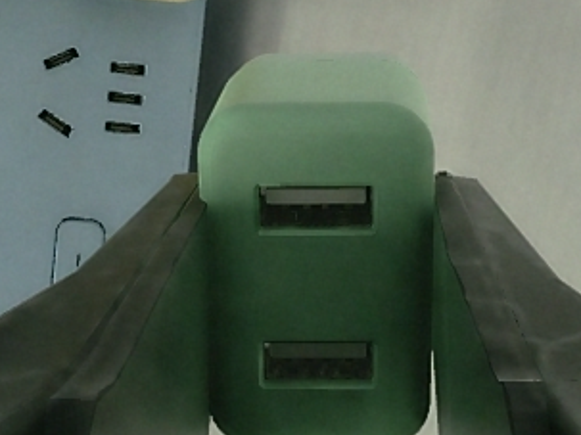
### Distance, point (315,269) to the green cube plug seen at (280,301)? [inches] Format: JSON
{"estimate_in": 0.2}

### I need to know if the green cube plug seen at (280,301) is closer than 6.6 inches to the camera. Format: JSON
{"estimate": true}

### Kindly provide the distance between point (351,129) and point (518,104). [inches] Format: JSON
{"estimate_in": 4.7}

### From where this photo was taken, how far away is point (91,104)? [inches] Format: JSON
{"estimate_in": 10.3}

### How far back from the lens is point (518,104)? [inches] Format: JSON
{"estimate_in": 9.5}

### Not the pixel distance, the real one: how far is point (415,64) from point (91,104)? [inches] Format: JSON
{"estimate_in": 2.7}

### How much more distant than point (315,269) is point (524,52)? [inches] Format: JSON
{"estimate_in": 4.2}

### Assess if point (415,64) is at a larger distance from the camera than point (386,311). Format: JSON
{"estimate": true}

